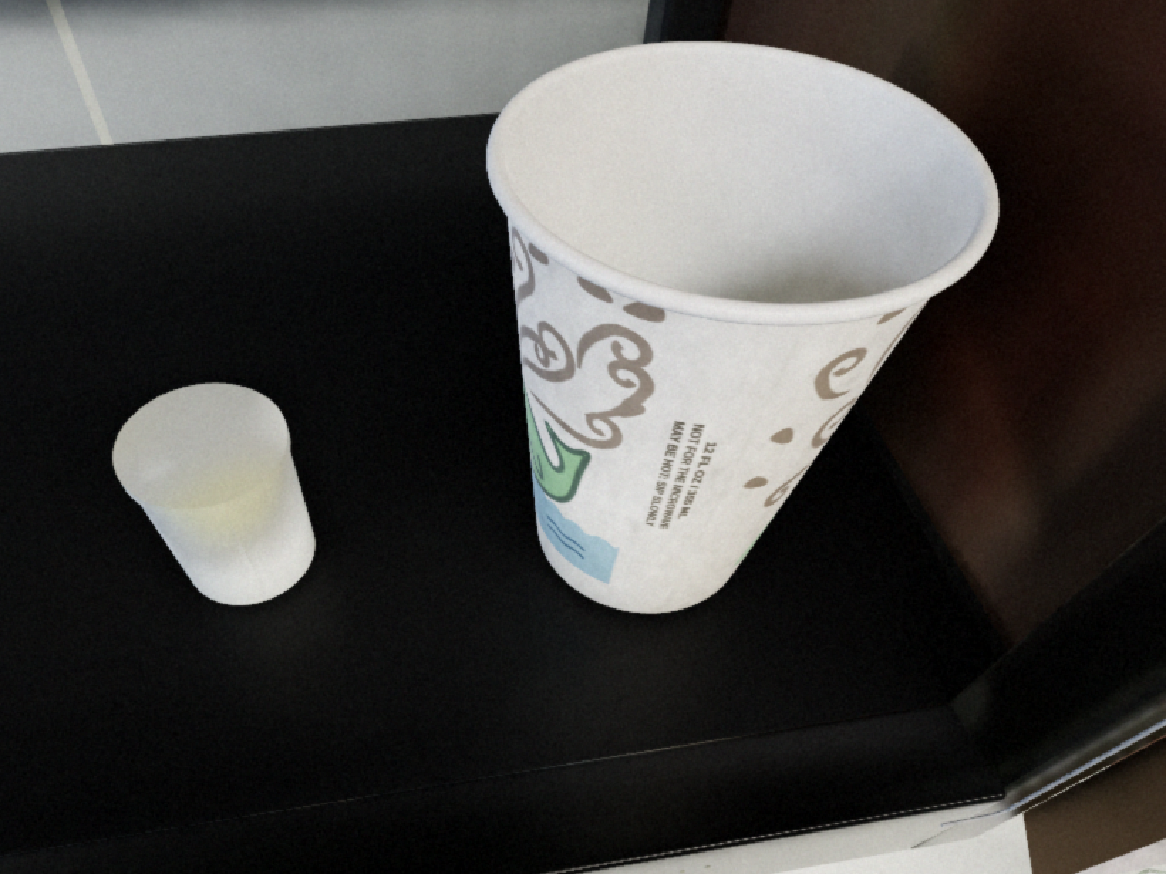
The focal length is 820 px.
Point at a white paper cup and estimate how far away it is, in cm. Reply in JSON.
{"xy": [733, 297], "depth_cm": 20.9}
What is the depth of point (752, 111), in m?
0.177
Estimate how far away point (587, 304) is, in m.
0.137
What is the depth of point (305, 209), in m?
0.334
